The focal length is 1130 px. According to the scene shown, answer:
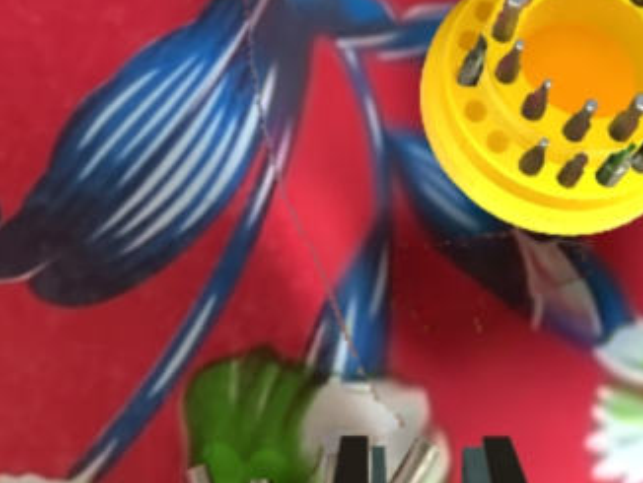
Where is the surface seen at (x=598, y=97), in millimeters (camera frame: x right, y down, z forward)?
(53, -28, 213)

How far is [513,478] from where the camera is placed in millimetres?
158

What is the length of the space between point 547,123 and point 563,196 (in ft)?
0.05

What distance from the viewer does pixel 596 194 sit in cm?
20.5

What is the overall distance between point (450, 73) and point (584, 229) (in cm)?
3.9

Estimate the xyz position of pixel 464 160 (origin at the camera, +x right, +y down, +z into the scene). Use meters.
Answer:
(0.027, -0.015, 0.214)

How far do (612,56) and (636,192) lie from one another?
0.03 metres

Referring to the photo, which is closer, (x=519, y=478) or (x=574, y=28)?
(x=519, y=478)

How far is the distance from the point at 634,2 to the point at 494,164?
0.04 m

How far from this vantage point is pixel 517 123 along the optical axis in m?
0.20

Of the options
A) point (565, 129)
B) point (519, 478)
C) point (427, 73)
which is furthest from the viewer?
point (427, 73)

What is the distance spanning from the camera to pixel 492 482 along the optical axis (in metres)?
0.16

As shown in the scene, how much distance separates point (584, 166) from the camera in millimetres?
206

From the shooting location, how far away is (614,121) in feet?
0.64

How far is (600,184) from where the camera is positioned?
0.679 ft

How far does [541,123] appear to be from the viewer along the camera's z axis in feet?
0.65

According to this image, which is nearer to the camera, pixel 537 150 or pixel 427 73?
pixel 537 150
